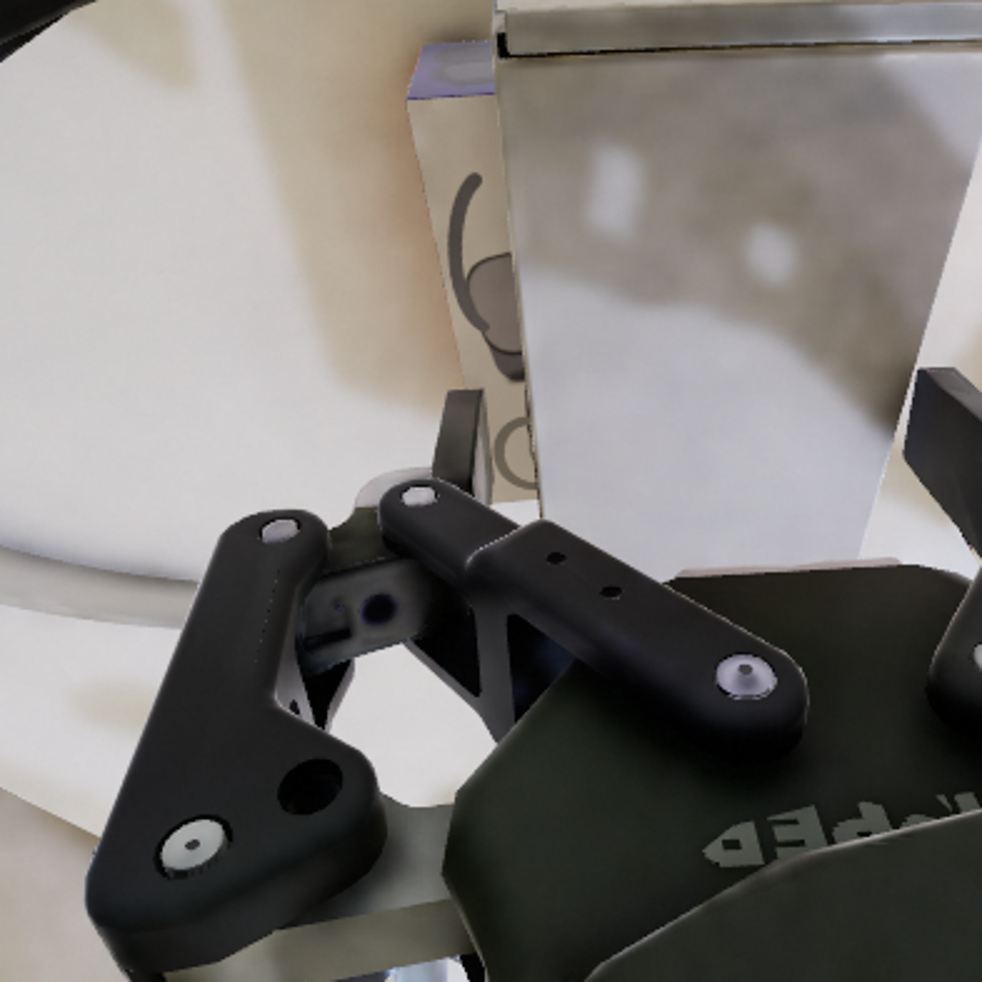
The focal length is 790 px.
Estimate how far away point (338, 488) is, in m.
0.293
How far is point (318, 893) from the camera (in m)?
0.070
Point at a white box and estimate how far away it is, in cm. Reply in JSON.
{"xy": [705, 261], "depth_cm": 13.7}
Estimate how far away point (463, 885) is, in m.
0.069
